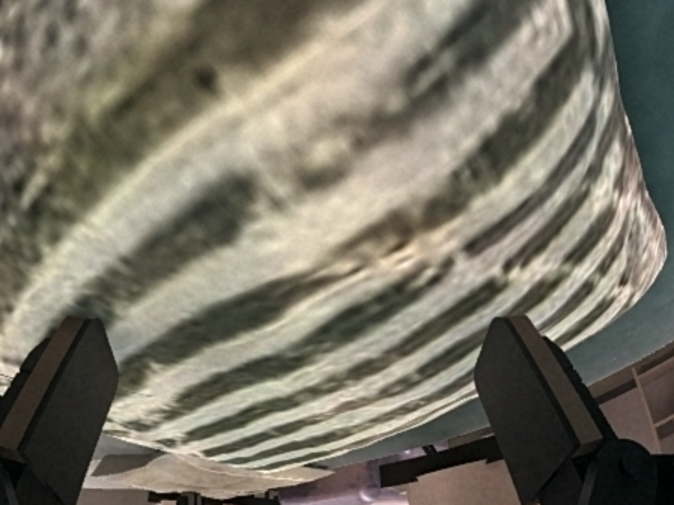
depth from camera for the point at x=470, y=414
=> I'd estimate 294 millimetres.
How far is the point at x=115, y=477 from me, looking through this camera?
=> It's about 364 millimetres away.
Give me the direct distance from the point at x=406, y=233 to the point at x=24, y=310.
=> My estimate is 85 millimetres.
At what distance from the camera does the point at x=545, y=53 appear?
=> About 56 millimetres from the camera.
